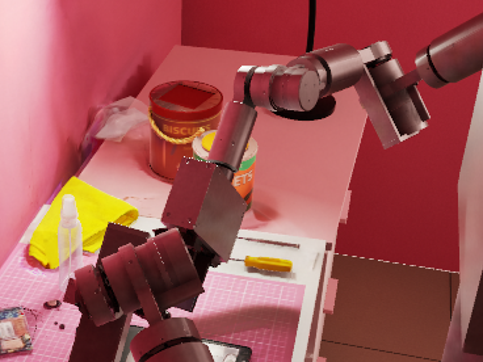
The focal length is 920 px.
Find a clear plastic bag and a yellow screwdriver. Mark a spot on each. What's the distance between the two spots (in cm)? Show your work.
Clear plastic bag: at (121, 122), depth ≈ 171.8 cm
Yellow screwdriver: at (281, 265), depth ≈ 134.9 cm
Gap in the image plane ≈ 34.7 cm
Depth gap = 171.8 − 134.9 = 36.9 cm
Straight-line distance = √(gap in the image plane² + depth gap²) = √(34.7² + 36.9²) = 50.7 cm
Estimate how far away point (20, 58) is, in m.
1.369
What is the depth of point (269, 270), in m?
1.366
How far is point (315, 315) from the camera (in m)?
1.542
